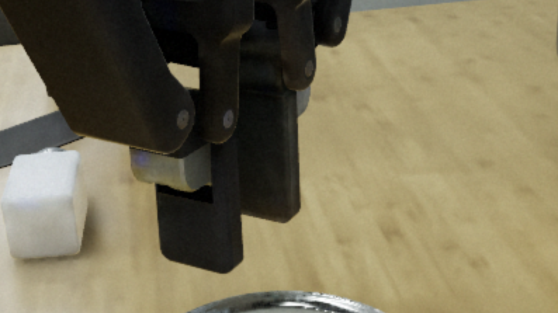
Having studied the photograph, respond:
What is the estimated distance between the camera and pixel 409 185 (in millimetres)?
532

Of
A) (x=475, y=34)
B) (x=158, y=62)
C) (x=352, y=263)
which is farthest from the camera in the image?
(x=475, y=34)

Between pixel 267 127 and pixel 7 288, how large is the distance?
0.771 feet

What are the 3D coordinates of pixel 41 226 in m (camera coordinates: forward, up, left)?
(0.464, -0.034, 0.115)

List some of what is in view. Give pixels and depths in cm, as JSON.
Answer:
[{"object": "white small bottle", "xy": [58, 221], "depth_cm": 46.4}]

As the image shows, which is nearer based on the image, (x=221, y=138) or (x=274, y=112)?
(x=221, y=138)

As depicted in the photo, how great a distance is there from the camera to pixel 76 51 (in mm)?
191

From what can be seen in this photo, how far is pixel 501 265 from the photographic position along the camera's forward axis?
45.5 centimetres

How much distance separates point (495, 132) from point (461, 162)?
1.86 inches

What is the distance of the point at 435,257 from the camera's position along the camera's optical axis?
46.3cm

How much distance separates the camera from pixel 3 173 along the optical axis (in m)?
0.567

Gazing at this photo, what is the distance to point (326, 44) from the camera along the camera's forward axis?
0.269m

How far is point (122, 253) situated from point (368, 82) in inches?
10.45

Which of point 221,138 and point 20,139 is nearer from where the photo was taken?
point 221,138

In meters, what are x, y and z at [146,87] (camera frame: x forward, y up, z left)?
(0.196, 0.014, 0.027)

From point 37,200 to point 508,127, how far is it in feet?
0.956

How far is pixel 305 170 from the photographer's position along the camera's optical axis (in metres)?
0.555

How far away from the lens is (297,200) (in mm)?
271
